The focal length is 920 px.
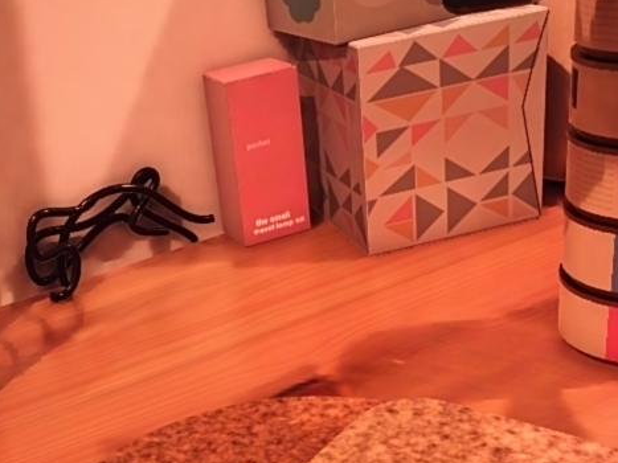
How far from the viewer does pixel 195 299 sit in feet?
1.707

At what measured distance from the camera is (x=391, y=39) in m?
0.514

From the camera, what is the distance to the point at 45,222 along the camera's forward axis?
541 mm

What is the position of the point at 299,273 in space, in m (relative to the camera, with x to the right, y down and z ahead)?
(-0.006, 0.025, 0.541)

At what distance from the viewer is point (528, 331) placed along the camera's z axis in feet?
1.497

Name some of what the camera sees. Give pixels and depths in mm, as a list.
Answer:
- black cord (105, 221): 557 mm

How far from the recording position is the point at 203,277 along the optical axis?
1.799 feet

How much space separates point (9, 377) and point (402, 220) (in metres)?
0.242

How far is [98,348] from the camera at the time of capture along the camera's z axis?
18.67 inches

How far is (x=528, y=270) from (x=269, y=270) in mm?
143

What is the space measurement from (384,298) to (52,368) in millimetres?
180

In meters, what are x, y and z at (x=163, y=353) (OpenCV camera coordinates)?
(-0.074, 0.062, 0.463)

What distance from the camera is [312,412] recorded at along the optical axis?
36.7cm

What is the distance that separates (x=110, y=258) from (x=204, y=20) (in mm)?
155

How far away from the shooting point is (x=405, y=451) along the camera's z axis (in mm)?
296
